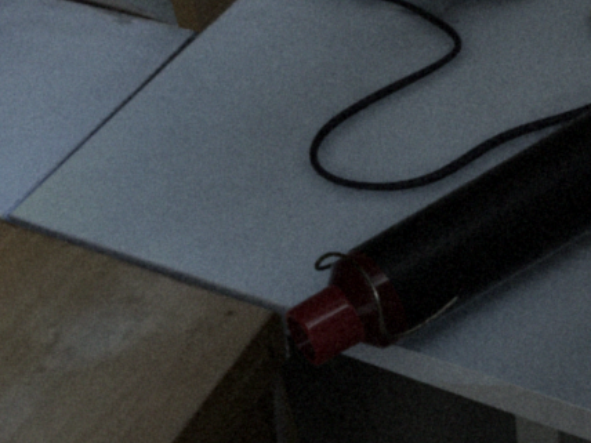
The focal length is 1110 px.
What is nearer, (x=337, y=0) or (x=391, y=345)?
(x=391, y=345)

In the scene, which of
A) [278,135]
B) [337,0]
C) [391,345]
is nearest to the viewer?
[391,345]

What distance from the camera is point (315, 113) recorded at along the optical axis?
58.7 cm

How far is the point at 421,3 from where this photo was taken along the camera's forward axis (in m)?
0.65

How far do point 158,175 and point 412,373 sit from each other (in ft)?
0.59

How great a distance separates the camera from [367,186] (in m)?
0.53

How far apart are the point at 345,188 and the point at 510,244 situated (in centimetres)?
11.1

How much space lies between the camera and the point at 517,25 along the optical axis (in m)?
0.61

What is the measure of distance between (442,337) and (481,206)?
0.06m

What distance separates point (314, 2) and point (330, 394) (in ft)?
0.83

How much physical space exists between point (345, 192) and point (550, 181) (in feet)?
0.36

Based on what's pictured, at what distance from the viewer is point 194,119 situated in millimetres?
603

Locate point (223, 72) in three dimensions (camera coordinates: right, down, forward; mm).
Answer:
(-41, -85, 633)

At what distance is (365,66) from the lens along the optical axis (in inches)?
24.05

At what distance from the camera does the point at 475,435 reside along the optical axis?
0.69 m

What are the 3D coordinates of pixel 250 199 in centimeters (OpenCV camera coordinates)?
(-2.2, -1.1, 54.3)

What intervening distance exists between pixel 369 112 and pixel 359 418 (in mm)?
226

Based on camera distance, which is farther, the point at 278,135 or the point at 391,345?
the point at 278,135

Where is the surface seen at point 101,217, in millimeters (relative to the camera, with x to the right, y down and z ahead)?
(-97, -2, 553)

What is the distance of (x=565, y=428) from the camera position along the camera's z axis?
1.419ft

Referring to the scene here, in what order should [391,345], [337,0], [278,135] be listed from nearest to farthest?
1. [391,345]
2. [278,135]
3. [337,0]

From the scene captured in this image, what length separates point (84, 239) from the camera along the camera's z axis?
54.2 centimetres
